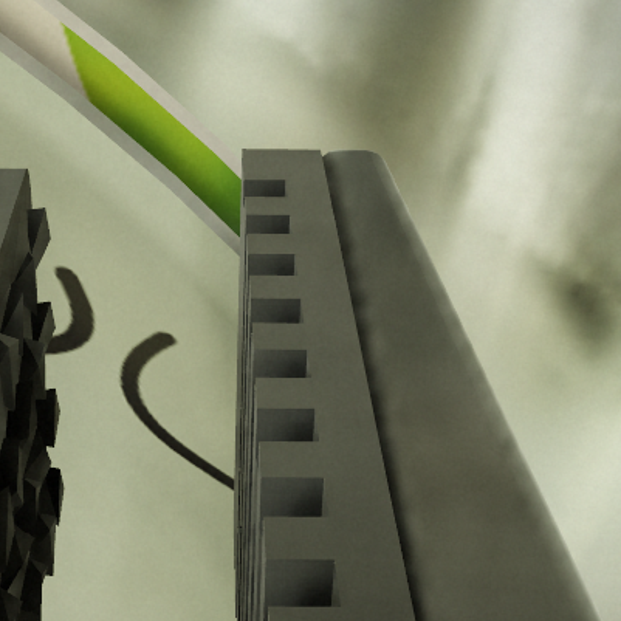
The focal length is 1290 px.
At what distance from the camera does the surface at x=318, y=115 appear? 11.5 centimeters.
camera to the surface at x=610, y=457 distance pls 13.6 centimeters.
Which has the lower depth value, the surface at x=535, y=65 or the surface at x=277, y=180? The surface at x=277, y=180.
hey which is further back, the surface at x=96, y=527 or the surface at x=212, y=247 The surface at x=96, y=527.
